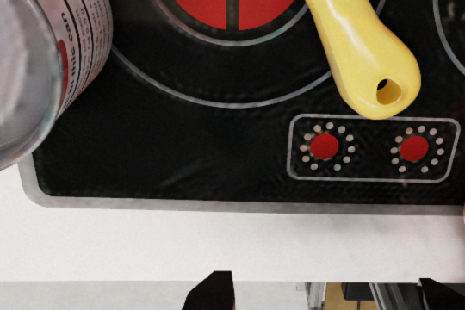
Must the end effector translate rightward to align with the spot at [109, 266]? Format: JSON
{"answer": false}
Must the end effector translate rightward to align with the knife at [357, 46]? Format: JSON
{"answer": true}
Must the end effector translate rightward to align with the spot at [375, 243]? Format: JSON
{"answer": true}
Must the end effector translate rightward to align with the spot at [54, 279]? Format: JSON
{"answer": false}
How far in front of the tool tip does the knife at [357, 46] sit along the gripper's axis, ignoring sideways offset? In inches, please. Format: JSON
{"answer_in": 1.8}
Estimate how much forward motion is left before the fingertips draw level with the spot at [375, 243]. In inches, please. Format: JSON
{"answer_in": 2.6}
